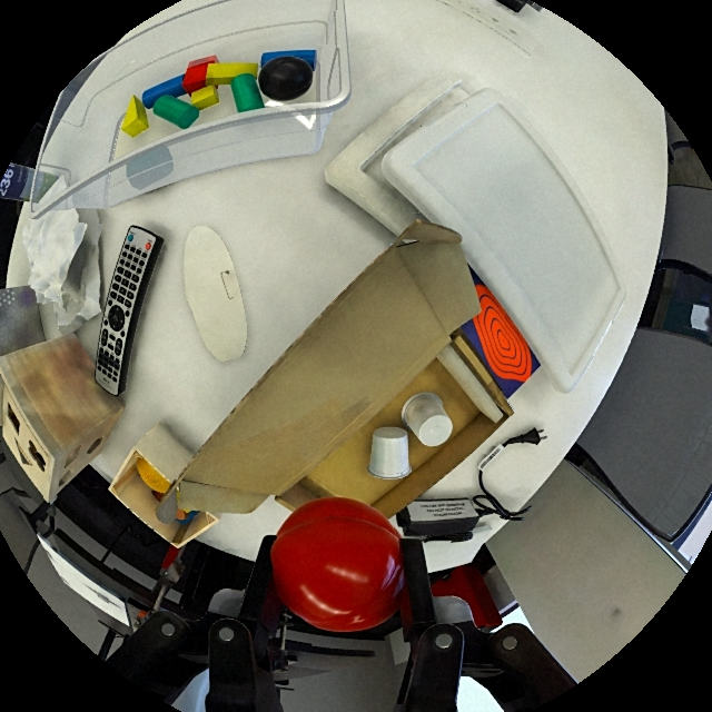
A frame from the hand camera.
The depth of the wooden shape sorter box located at [69, 412] is 18.1 cm.
The picture puts the white translucent plastic lid located at [566, 283] at a depth of 23.2 cm.
The z-distance from the camera to the open cardboard box located at [345, 354] is 18.7 cm.
The wooden shape sorter box located at [69, 412] lies at a distance from the black power adapter located at [457, 514] of about 50.3 cm.
The point at [328, 200] has a depth from the camera of 24.0 cm.
The depth of the point at [214, 502] is 21.2 cm.
Compared with the black silver remote control located at [118, 302], the black power adapter located at [457, 514] is farther from the lens by 9.0 cm.
Between the white translucent plastic lid located at [566, 283] and the open cardboard box located at [345, 354], the distance is 25.7 cm.
